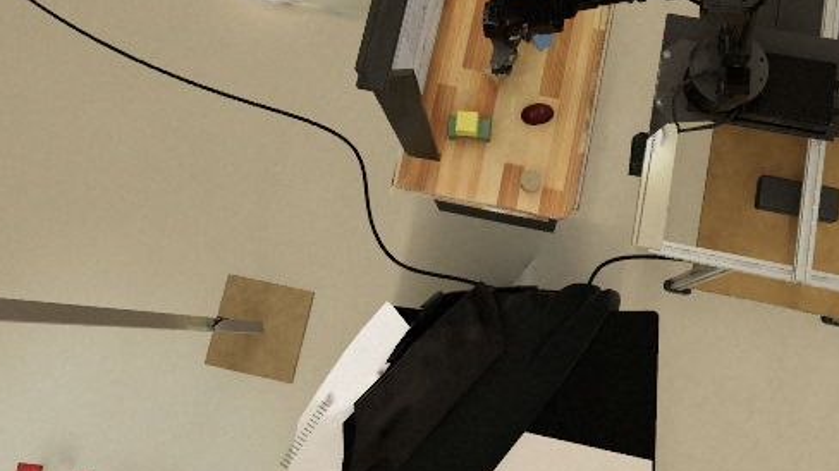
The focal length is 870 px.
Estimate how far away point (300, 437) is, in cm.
121.1
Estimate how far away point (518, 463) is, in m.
1.186
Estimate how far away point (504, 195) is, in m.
1.232
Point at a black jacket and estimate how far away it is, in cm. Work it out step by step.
Pixel: (461, 360)
Edge pixels: (387, 359), (508, 452)
Size in pixels = √((508 - 387)² + (452 - 359)²) = 153 px
Physical size ≈ 20.8 cm
Depth = focal length · physical size / size in pixels = 870 · 20.8 / 153 = 118.3 cm
